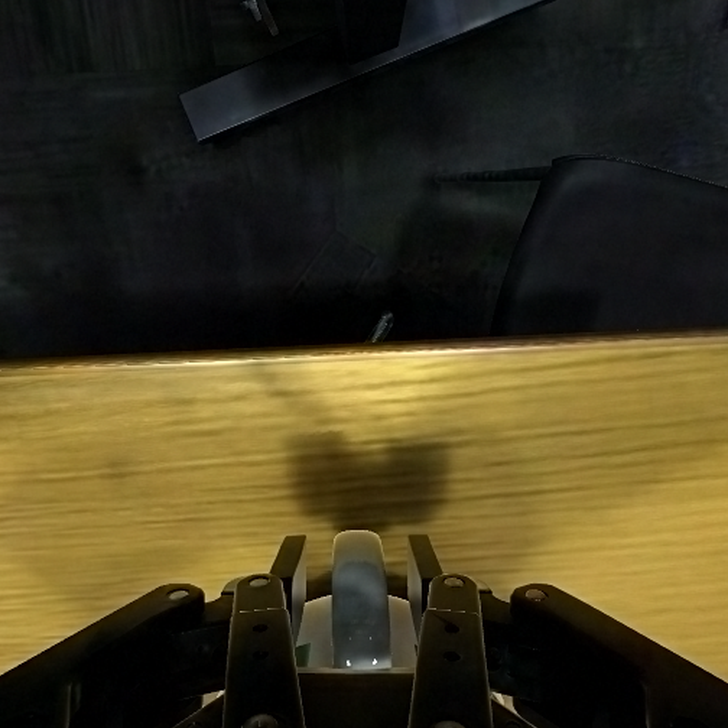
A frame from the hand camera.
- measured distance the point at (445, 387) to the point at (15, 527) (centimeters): 19
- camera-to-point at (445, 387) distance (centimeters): 20
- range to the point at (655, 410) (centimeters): 20
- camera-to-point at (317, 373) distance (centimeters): 19
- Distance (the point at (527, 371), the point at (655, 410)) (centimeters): 5
